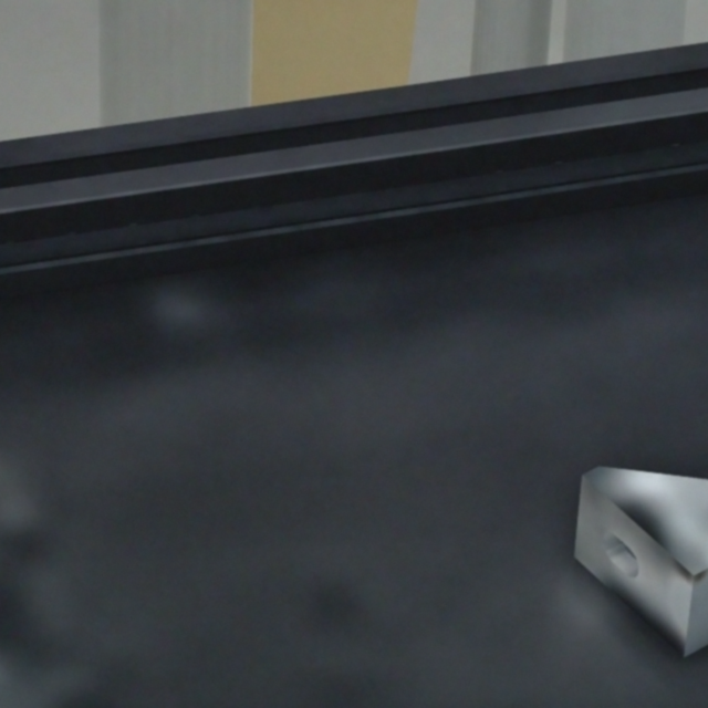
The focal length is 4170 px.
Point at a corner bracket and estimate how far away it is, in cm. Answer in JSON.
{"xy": [669, 555], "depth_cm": 65.9}
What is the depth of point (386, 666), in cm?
66.3
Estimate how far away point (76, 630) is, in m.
0.664
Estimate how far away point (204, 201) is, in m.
0.720
